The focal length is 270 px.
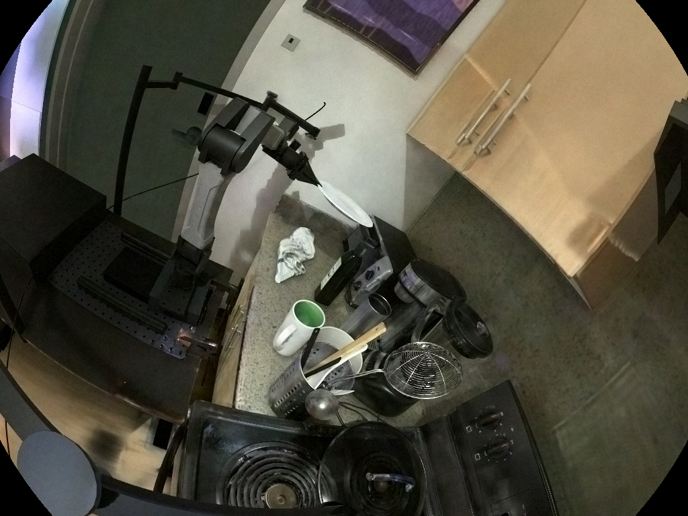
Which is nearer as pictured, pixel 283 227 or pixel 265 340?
pixel 265 340

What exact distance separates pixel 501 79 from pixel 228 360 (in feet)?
4.393

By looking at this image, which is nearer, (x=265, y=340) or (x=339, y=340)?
(x=265, y=340)

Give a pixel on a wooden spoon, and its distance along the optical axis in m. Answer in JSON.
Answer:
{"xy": [347, 351], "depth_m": 0.499}

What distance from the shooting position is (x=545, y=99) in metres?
0.413

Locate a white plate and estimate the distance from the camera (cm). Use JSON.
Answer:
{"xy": [348, 211], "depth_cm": 82.7}

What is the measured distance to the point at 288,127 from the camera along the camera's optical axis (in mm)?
682

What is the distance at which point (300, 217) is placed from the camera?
114.6 cm

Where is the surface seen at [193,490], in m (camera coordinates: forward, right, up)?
(0.262, -0.238, -0.367)

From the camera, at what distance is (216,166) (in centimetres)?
43.0

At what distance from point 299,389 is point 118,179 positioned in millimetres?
844

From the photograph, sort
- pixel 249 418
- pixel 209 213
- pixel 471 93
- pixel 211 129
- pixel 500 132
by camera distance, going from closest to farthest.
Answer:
pixel 211 129, pixel 249 418, pixel 209 213, pixel 500 132, pixel 471 93

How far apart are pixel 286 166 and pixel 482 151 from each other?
0.540 m

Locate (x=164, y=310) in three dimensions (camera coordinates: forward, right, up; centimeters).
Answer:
(51.8, -41.7, -12.1)

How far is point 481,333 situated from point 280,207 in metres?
0.898

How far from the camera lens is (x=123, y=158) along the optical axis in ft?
1.967

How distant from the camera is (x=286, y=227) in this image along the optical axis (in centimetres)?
109.4

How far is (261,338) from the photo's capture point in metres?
0.643

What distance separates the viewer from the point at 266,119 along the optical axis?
1.368ft

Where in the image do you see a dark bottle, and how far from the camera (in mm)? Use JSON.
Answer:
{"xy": [339, 276], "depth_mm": 803}
